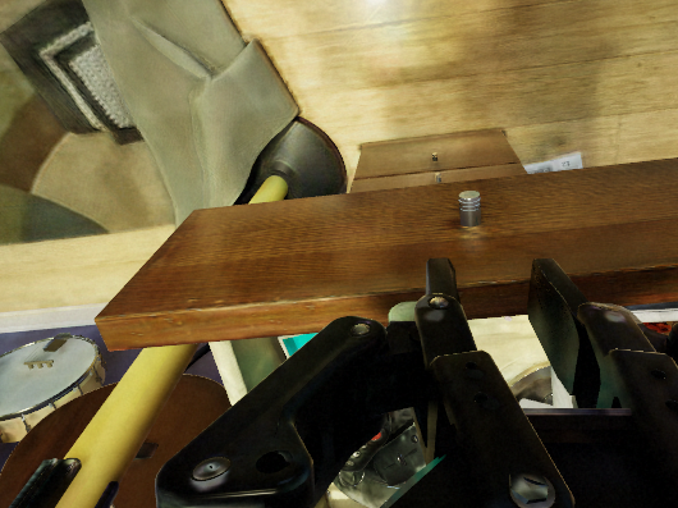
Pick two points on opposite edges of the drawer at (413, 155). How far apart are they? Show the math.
True size ≈ 34.9 cm
Edges: (358, 161), (510, 145)
Apparent size = √((510 − 358)² + (161 − 145)²) = 153 px
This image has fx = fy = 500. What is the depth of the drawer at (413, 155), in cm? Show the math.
Distance from the camera = focal length × true size / apparent size = 500 × 34.9 / 153 = 114.1 cm
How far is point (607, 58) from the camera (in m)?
1.194
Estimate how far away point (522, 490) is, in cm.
6.7
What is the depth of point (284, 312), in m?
0.220
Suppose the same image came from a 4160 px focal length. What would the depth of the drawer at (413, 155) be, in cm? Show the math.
Distance from the camera = focal length × true size / apparent size = 4160 × 34.9 / 153 = 948.9 cm
